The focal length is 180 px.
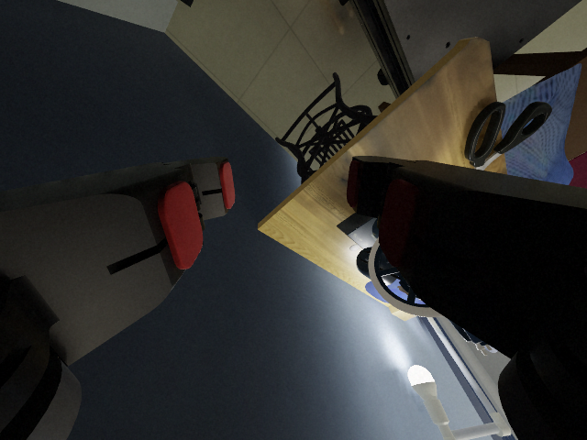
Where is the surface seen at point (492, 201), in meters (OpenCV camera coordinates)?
(0.049, -0.005, 0.044)

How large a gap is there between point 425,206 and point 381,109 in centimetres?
110.5

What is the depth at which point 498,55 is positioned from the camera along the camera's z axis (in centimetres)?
52.6

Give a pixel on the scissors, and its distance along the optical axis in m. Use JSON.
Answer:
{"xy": [517, 131], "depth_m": 0.284}

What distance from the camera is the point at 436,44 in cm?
49.6

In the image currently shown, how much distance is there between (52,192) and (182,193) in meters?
0.032

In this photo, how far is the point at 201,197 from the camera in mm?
122

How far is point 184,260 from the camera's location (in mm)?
72

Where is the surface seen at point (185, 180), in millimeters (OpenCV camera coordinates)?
(-49, -18, 83)

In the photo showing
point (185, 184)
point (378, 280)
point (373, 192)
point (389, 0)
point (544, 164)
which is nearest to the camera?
point (185, 184)

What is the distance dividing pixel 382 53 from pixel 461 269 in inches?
32.48

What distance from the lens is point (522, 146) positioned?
469 mm

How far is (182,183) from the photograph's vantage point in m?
0.074

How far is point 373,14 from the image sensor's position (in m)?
0.542

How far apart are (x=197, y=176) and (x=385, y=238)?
0.378 feet

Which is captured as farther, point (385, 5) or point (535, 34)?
point (535, 34)

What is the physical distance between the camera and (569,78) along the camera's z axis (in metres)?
0.403

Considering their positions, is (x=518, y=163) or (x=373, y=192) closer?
(x=373, y=192)
